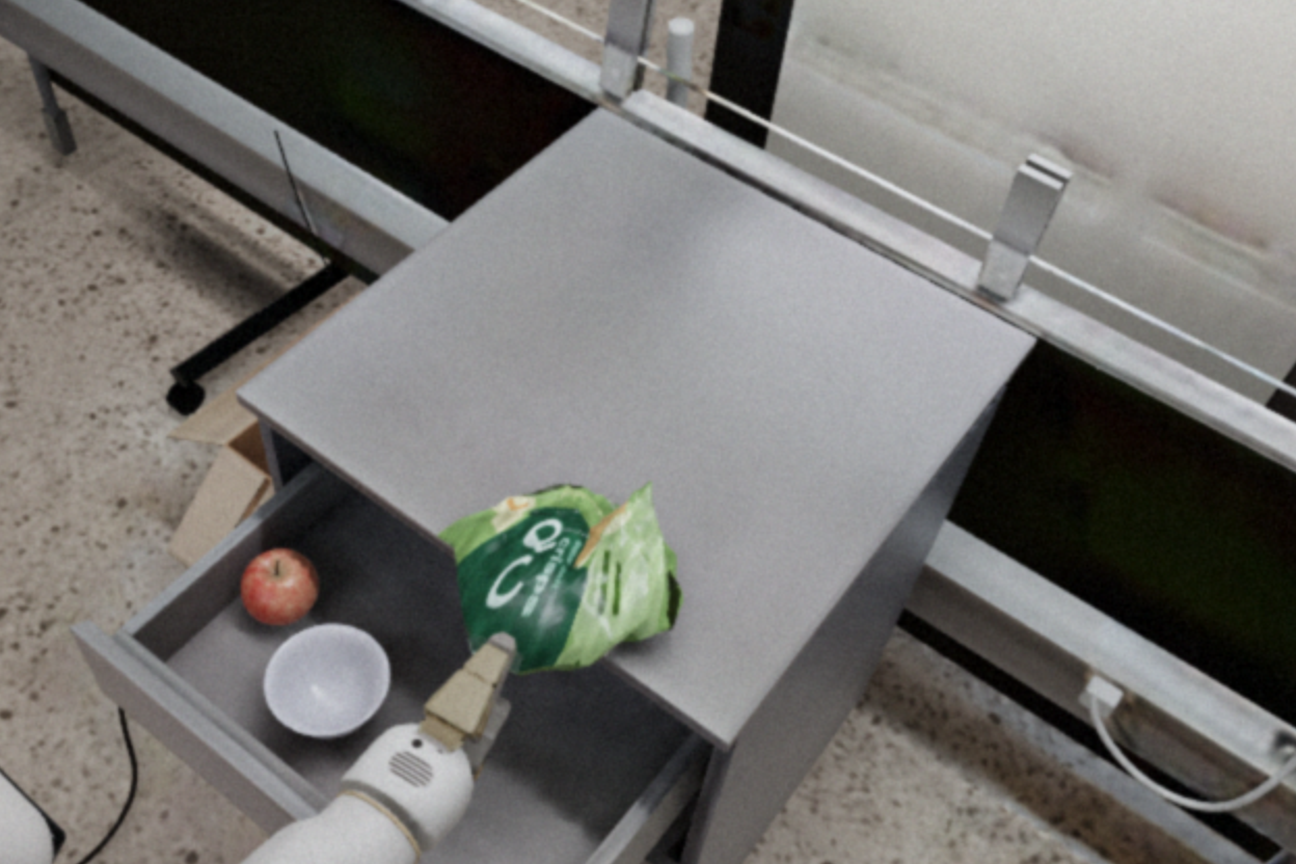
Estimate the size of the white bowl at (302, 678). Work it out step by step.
Physical size ~ 12.4 cm
Edge pixels: (282, 724), (371, 635)
Size in the image = sqrt((371 - 282)**2 + (724 - 635)**2) = 126 px
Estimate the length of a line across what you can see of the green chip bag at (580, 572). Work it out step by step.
Physical size ~ 18.6 cm
Edge pixels: (461, 606), (668, 548)
Size in the image = sqrt((668 - 461)**2 + (606 - 548)**2) = 215 px
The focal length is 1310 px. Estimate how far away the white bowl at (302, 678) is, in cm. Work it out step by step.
Distance from the camera = focal length * physical size / size in the image = 1310 * 12.4 / 126 = 128.9 cm
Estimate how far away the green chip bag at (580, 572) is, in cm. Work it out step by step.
Distance from the camera = focal length * physical size / size in the image = 1310 * 18.6 / 215 = 113.3 cm
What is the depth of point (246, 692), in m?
1.353
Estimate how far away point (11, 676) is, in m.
1.957
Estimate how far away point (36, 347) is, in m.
2.357
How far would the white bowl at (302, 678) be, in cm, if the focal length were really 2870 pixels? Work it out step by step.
Distance from the camera = focal length * physical size / size in the image = 2870 * 12.4 / 126 = 282.4 cm
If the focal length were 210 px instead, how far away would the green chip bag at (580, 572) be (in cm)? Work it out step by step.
Distance from the camera = focal length * physical size / size in the image = 210 * 18.6 / 215 = 18.2 cm
